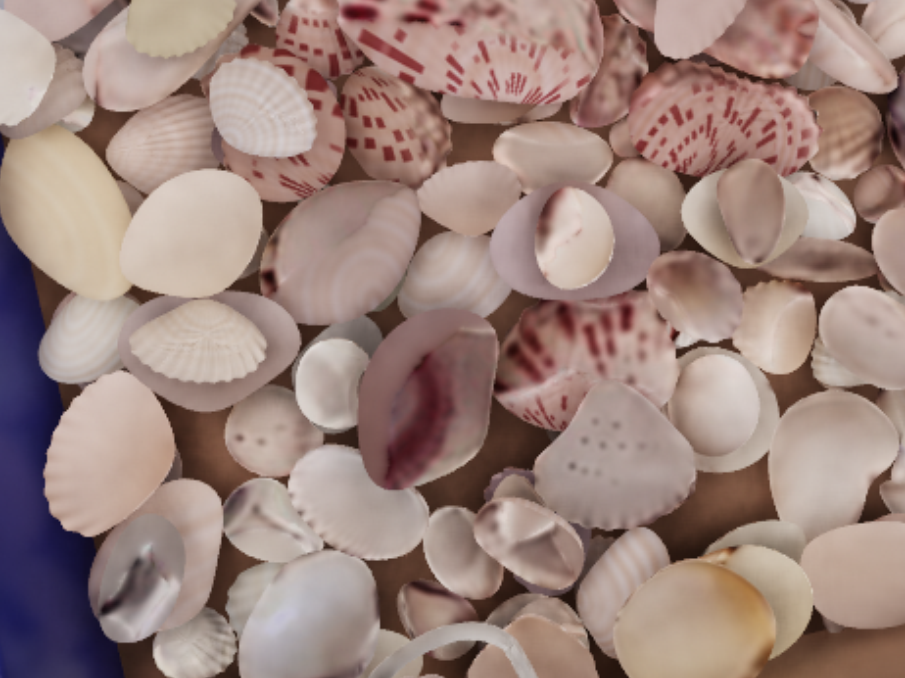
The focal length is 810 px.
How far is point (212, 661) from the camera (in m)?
0.178
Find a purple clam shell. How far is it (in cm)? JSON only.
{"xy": [441, 390], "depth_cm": 17.1}
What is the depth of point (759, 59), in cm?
17.6
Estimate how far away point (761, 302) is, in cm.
18.2
